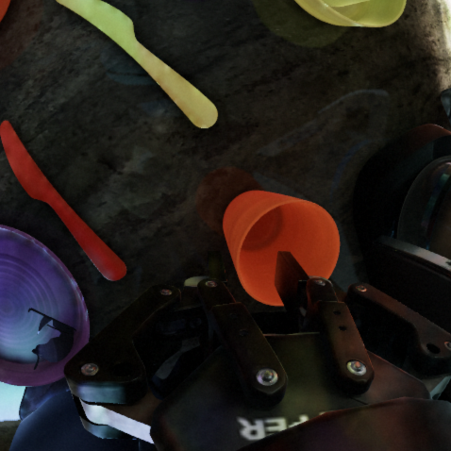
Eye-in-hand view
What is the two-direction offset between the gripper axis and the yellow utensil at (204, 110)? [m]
0.021 m to the left and 0.091 m up.
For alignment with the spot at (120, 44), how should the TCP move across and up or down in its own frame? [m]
0.086 m to the left and 0.148 m up.
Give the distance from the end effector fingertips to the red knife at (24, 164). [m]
0.194 m.
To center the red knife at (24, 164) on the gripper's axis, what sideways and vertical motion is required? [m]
0.169 m to the left and 0.058 m up.
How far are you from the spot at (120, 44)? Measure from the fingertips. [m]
0.192 m.
